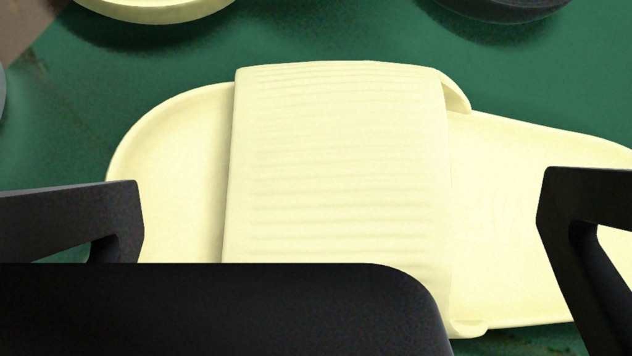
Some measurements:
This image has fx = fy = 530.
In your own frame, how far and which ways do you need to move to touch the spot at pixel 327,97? 0.001 meters to the left, 0.005 meters up, 0.069 meters forward.
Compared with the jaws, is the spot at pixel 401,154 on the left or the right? Right.
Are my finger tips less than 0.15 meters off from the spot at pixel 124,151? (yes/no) Yes.
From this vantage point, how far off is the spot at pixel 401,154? 0.166 meters.
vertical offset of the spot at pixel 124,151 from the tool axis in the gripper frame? 0.016 meters down.
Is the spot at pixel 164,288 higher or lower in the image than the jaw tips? Lower.
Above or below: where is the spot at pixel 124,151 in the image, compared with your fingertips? Above.
